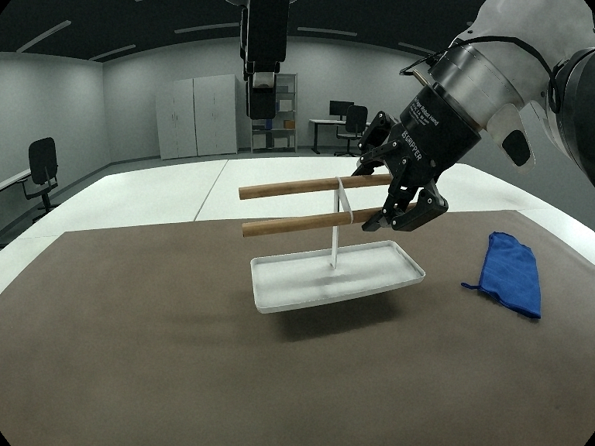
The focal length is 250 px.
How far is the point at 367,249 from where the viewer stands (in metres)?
0.40

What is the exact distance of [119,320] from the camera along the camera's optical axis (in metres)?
0.29

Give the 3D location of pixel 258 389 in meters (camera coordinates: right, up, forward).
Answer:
(-0.043, -0.182, 0.231)

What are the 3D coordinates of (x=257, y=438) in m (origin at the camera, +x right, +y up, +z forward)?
(-0.039, -0.209, 0.177)

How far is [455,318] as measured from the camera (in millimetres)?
310

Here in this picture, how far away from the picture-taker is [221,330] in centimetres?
30.5

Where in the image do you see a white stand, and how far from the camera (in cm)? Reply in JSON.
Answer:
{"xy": [307, 284], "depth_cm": 32.9}

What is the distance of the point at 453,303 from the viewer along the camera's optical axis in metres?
0.34

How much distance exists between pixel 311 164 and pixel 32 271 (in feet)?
3.78

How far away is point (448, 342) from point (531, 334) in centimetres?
17.0

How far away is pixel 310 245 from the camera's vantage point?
0.51 metres

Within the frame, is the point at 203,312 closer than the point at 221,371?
No

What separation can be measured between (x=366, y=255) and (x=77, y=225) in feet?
2.79

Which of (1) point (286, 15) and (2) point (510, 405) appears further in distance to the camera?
(2) point (510, 405)

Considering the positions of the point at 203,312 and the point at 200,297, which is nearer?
the point at 203,312

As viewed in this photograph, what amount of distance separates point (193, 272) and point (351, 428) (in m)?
0.35

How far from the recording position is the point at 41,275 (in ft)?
1.15

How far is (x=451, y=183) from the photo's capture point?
3.210ft

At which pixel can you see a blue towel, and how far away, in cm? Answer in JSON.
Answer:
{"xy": [521, 289], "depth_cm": 33.5}
